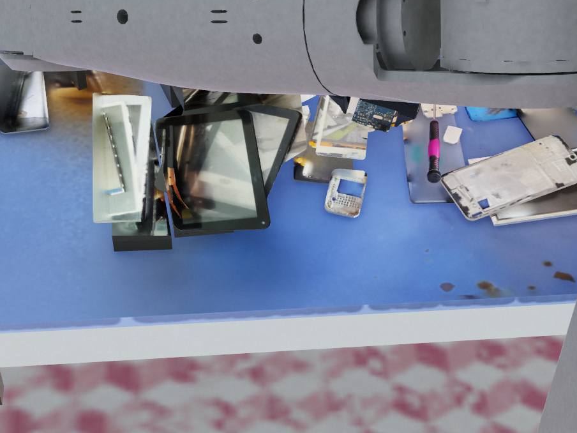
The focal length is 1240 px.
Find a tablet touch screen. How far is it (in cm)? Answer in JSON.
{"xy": [214, 168], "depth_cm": 147.7}
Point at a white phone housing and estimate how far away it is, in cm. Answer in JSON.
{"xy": [344, 190], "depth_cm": 149.8}
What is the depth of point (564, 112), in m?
1.606
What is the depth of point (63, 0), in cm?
93.4
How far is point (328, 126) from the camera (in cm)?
153.5
